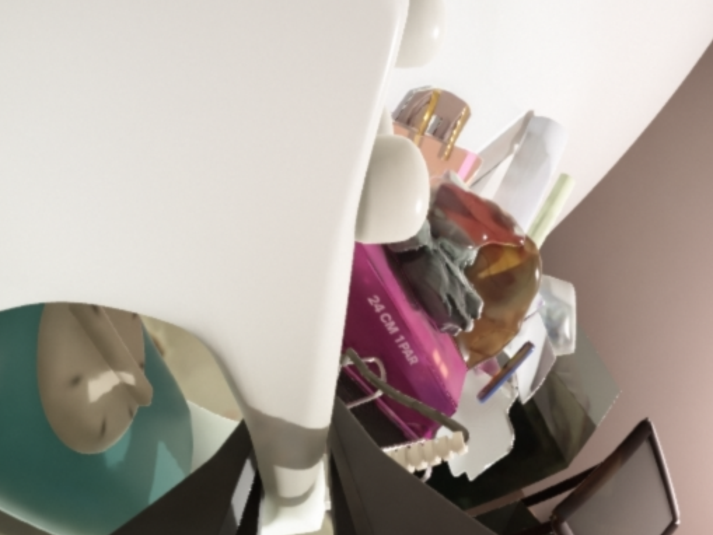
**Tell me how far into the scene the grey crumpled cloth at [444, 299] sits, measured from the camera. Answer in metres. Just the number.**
0.427

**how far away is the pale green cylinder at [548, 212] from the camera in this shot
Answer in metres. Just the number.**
0.810

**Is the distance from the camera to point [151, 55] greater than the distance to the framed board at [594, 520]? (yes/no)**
No.

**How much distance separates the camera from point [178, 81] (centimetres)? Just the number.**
2.6

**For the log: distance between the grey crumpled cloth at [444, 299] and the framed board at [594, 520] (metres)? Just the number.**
0.901

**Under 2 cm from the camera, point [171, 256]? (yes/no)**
No.

